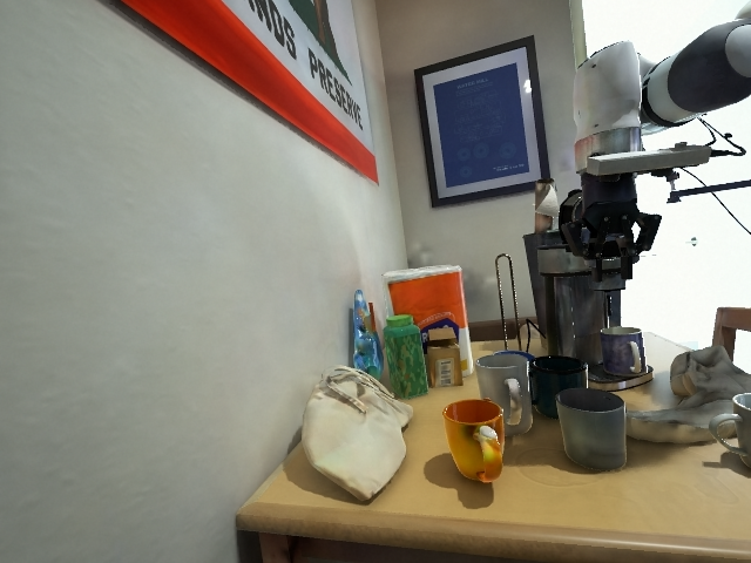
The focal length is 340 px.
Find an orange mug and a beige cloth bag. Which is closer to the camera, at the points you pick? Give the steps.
Orange mug: at (478, 429), depth: about 47.1 cm
Beige cloth bag: at (353, 425), depth: about 54.7 cm
Depths: 47.1 < 54.7
Answer: orange mug
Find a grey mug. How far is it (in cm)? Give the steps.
Location: (594, 408)
Edges: (591, 388), (591, 468)
Apparent size = 468 - 388 = 80 px
True size: about 11.9 cm
Depth = focal length * true size / apparent size = 340 * 11.9 / 80 = 50.6 cm
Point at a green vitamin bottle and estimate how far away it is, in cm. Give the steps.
Location: (401, 355)
Edges: (400, 327), (411, 397)
Apparent size = sqrt((411 - 400)^2 + (397 - 327)^2) = 71 px
True size: about 17.0 cm
Depth = focal length * true size / apparent size = 340 * 17.0 / 71 = 81.4 cm
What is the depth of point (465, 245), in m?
1.970
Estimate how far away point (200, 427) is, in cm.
45.0
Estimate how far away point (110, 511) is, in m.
0.335
